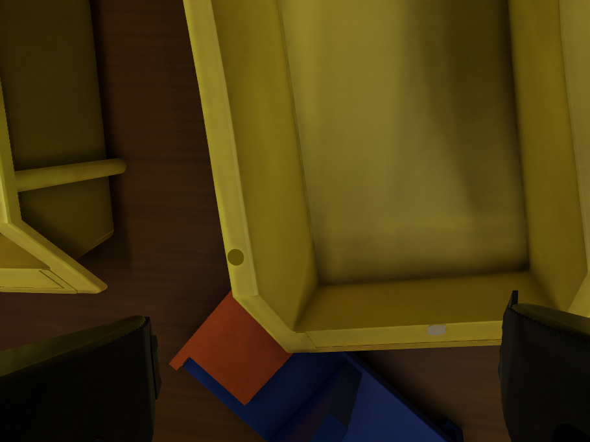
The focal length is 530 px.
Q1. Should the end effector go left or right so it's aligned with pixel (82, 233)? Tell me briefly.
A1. Pixel (82, 233) lies to the gripper's left.

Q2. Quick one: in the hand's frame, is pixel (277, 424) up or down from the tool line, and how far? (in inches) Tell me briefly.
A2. Shift 5.0 inches down.

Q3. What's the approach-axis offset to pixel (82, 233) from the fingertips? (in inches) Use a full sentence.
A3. The remaining forward travel before the fingers are even with pixel (82, 233) is 6.2 inches.

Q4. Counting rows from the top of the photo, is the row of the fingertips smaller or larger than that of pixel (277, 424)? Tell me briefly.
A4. The row number is smaller for the fingertips.

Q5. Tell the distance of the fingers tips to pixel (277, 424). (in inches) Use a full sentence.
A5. The gap from the gripper tips to pixel (277, 424) is around 7.3 inches.

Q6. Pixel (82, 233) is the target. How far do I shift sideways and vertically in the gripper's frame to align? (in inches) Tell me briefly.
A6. Shift 4.4 inches left and 1.6 inches down.

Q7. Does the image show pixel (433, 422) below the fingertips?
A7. Yes.

